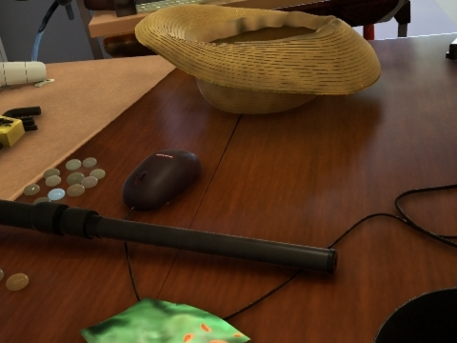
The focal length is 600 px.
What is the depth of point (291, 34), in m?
0.861
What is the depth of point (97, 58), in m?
1.244
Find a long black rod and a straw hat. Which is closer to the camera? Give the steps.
Long black rod: pixel (99, 227), depth ≈ 54.4 cm
Straw hat: pixel (334, 53), depth ≈ 71.3 cm
Depths: 54.4 < 71.3
Answer: long black rod
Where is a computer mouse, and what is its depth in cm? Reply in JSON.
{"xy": [148, 181], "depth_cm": 60.6}
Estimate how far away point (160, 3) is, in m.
1.136
